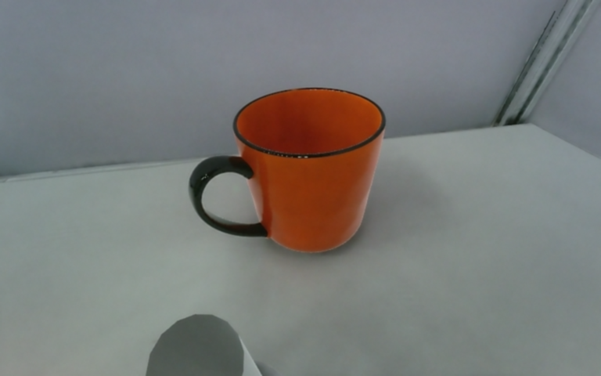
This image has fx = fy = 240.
1. From this vantage point, how far off is point <478, 305>?
(A) 5.6 inches
(B) 11.0 inches
A
2. From this vantage point, how far off is the orange cup seen at <298, 187>?
(A) 17.2 inches
(B) 4.8 inches
(C) 9.1 inches
B
3. From this vantage point, how far off is point <75, 304>?
(A) 3.0 inches
(B) 5.9 inches
B
4. From this vantage point, how far off is point <308, 348>?
(A) 5.0 inches
(B) 2.7 inches
A
5. From this vantage point, how far off is point <519, 207>?
(A) 12.0 inches
(B) 7.8 inches
B
